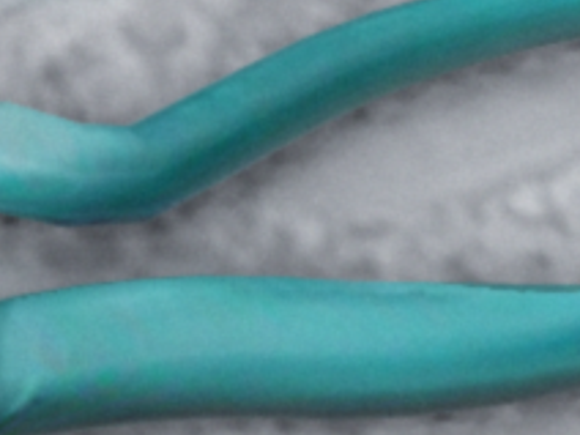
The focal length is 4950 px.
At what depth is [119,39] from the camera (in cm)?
56.5

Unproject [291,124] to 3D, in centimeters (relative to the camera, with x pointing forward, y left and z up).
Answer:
(55.3, 0.0, 1.0)

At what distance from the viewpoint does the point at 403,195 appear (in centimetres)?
56.4

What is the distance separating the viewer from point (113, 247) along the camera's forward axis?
1.819ft

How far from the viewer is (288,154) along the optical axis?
563 mm

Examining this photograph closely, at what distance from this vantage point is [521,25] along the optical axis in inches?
22.13

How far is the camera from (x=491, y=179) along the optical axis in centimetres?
56.7

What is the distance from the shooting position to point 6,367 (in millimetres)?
530

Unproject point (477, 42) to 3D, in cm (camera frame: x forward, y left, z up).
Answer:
(56.1, -2.1, 2.0)

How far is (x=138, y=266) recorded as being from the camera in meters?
0.554

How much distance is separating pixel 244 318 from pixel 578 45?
64 millimetres

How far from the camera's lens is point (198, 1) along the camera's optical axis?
569mm

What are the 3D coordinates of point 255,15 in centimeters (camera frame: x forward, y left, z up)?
(56.9, 0.4, 2.3)
